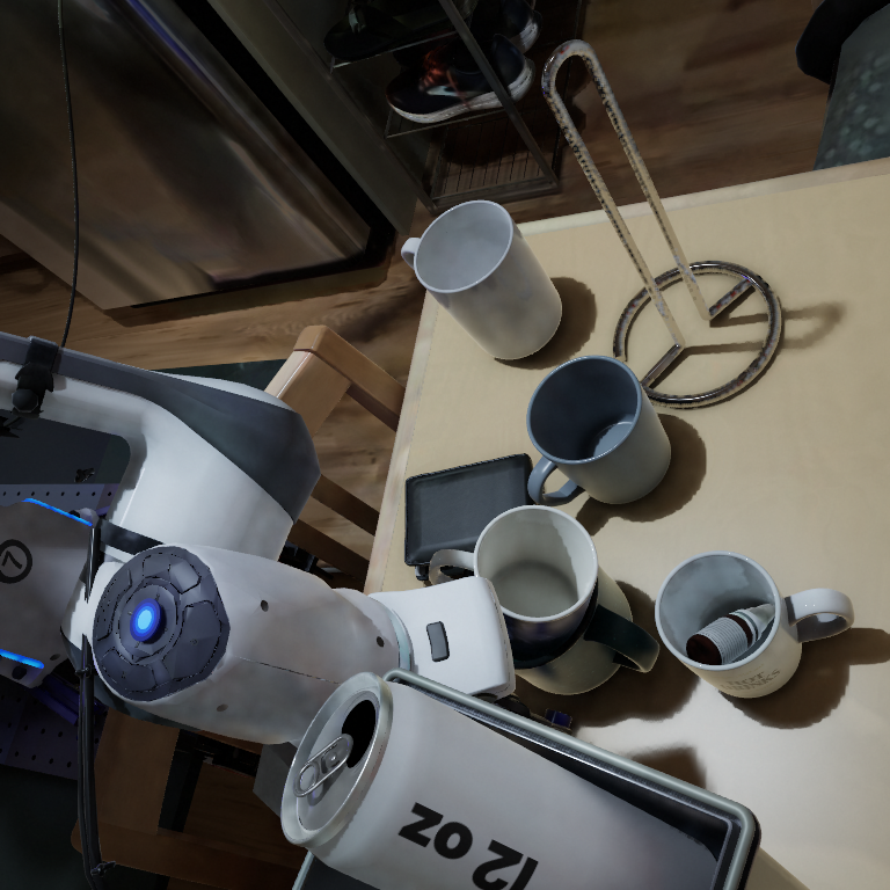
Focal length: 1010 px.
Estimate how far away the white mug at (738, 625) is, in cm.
67.6
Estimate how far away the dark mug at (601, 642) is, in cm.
71.9
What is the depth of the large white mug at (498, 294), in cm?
84.7
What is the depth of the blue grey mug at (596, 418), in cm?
77.6
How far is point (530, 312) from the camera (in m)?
0.83
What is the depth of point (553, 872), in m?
0.30
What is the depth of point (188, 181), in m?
1.87
